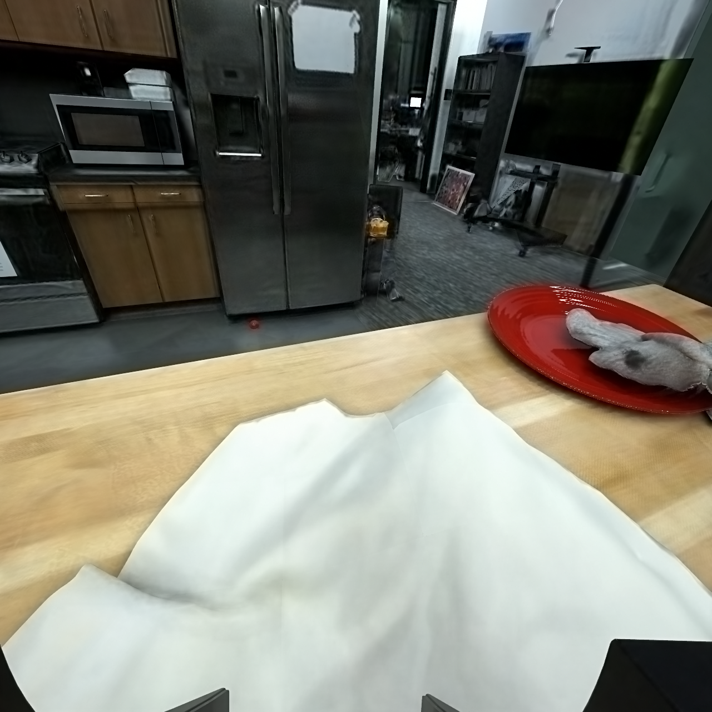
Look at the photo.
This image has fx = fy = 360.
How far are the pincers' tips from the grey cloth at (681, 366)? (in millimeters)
Approx. 402 millimetres

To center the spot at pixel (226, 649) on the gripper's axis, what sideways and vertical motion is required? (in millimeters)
53 millimetres to the left, 32 millimetres down

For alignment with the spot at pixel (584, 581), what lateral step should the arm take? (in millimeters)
127 millimetres to the right

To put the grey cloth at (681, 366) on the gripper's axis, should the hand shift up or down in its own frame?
Up

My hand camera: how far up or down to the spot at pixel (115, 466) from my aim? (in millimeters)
13 millimetres up

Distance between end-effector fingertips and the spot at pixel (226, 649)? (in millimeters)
Approx. 80 millimetres

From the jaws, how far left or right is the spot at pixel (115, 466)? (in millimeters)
176 millimetres to the left

